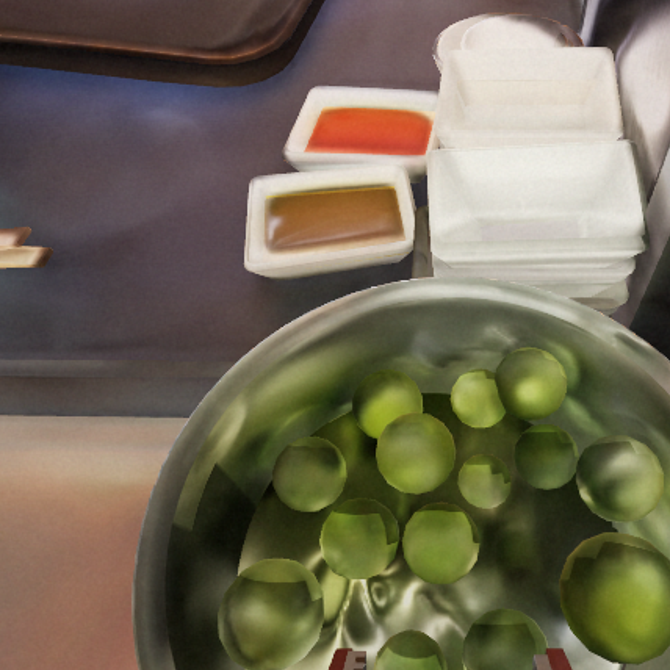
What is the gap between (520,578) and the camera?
0.569 ft

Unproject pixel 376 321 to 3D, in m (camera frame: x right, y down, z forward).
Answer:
(0.015, -0.004, 0.194)

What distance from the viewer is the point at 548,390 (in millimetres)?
181

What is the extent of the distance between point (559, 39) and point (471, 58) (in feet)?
0.23

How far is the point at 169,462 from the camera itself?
0.17 m

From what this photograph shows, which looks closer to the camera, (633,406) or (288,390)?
(633,406)

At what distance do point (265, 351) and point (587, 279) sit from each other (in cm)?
11.9

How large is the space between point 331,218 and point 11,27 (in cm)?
33.8

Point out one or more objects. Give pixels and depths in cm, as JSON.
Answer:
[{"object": "sauce dish", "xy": [587, 227], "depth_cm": 22.3}, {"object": "lime", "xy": [615, 575], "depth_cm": 14.0}]

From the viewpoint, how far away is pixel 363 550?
17.6 cm

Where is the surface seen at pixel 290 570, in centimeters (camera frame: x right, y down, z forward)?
(-1.2, 6.6, 16.8)

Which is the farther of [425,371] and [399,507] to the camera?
[425,371]

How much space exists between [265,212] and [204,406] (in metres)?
0.15

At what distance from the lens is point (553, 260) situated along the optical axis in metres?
0.21

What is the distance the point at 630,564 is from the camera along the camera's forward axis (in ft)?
0.46

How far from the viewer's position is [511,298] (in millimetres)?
183

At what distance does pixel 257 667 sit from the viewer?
0.16m
